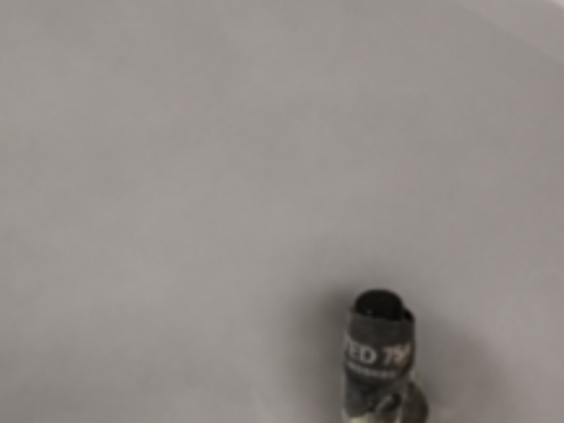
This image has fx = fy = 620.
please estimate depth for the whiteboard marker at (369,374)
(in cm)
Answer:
Roughly 17.1 cm
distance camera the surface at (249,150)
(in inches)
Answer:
Roughly 7.2 in
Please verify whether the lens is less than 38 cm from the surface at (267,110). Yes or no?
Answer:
Yes
